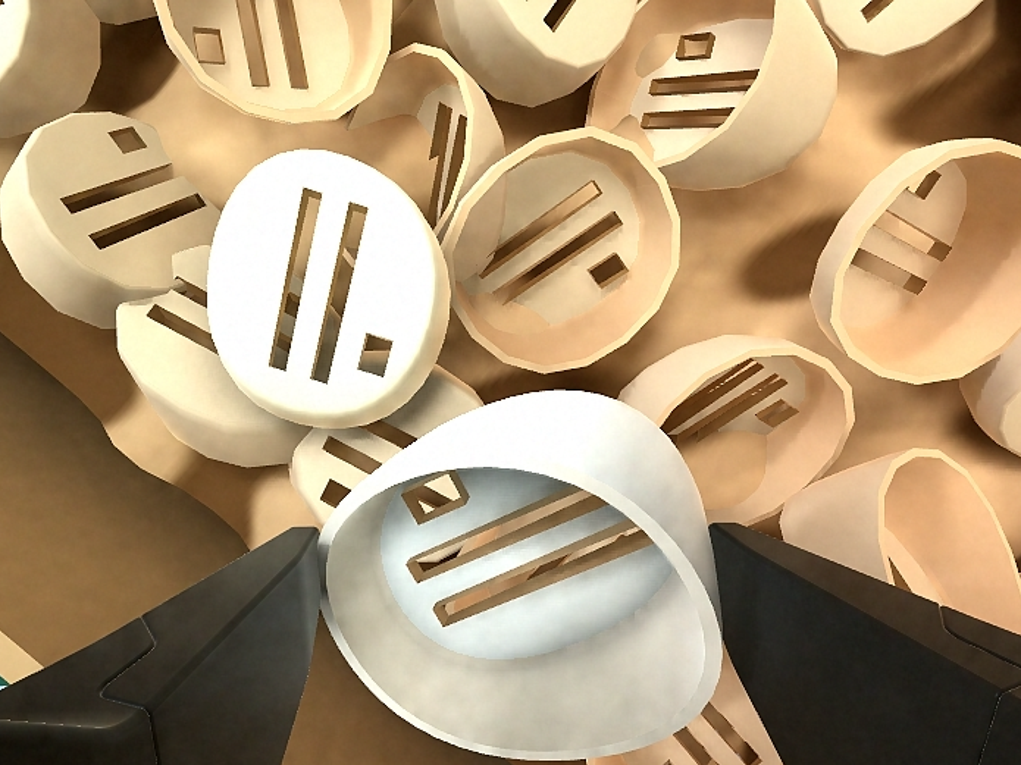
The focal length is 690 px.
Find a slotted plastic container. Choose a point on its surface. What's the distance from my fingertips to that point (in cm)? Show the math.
Where the fingertips would meet: at (507, 557), depth ≈ 10.9 cm
Slotted plastic container: at (645, 645), depth ≈ 11.2 cm
Forward = object depth - fingertip depth = 11.2 - 10.9 = 0.3 cm
Right of the fingertips ≈ 2.3 cm
Down from the fingertips ≈ 1.5 cm
Straight-line distance = sqrt(forward^2 + right^2 + down^2) = sqrt(0.3^2 + 2.3^2 + 1.5^2) = 2.8 cm
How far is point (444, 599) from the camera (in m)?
0.12
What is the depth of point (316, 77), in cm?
17.6
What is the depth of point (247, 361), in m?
0.15
